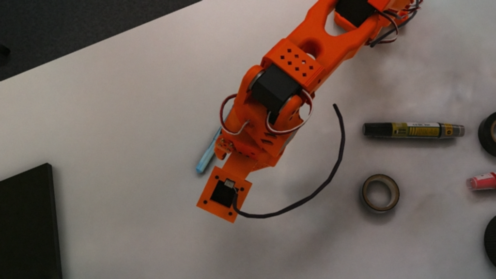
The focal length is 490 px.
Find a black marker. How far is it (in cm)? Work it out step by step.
Location: (426, 131)
Edge pixels: (391, 130), (464, 130)
Size in the image = 464 - 391 = 73 px
Actual size: about 9.7 cm
Distance from the camera = focal length * actual size / size in the image = 490 * 9.7 / 73 = 65.1 cm
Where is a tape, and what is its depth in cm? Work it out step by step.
Location: (364, 200)
Edge pixels: (361, 202), (397, 184)
Size in the image = sqrt((397 - 361)^2 + (202 - 184)^2) = 40 px
Actual size: about 5.0 cm
Distance from the camera = focal length * actual size / size in the image = 490 * 5.0 / 40 = 61.2 cm
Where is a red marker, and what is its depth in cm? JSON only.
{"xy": [491, 178], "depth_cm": 61.7}
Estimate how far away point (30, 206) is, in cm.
59.6
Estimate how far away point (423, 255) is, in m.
0.609
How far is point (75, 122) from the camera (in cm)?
64.2
